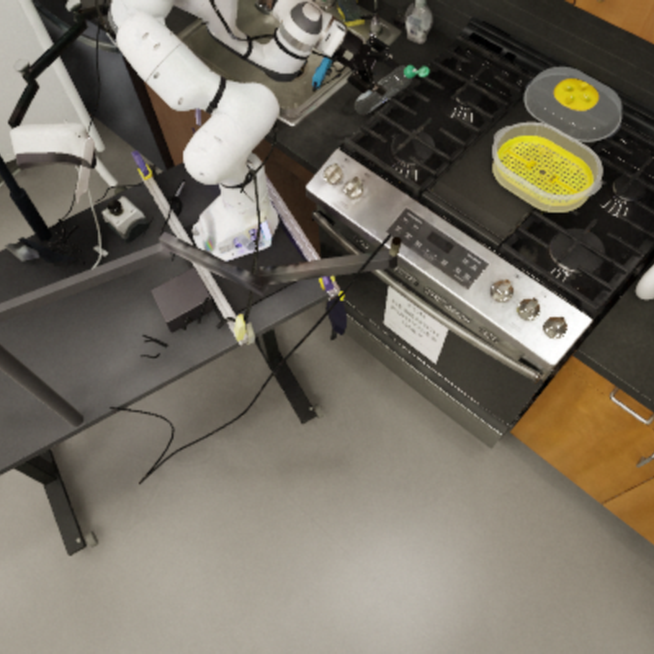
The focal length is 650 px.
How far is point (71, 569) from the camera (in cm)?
219.8
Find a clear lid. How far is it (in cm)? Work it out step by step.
Pixel: (545, 94)
Edges: (529, 80), (620, 127)
Size in pixels = √((620 − 529)² + (127 − 80)²) = 102 px
Physical size ≈ 24.9 cm
Depth = focal length × physical size / size in pixels = 650 × 24.9 / 102 = 158.7 cm
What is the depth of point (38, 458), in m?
2.172
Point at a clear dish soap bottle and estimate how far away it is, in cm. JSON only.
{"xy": [396, 82], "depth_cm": 164.2}
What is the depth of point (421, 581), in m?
2.085
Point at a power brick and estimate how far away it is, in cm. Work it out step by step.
Pixel: (183, 301)
Edges: (160, 312), (205, 287)
Size in pixels = √((205 − 160)² + (312 − 287)²) = 51 px
Physical size ≈ 12.2 cm
Depth = focal length × physical size / size in pixels = 650 × 12.2 / 51 = 155.5 cm
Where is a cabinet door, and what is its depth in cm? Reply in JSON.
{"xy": [623, 445], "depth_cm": 168.3}
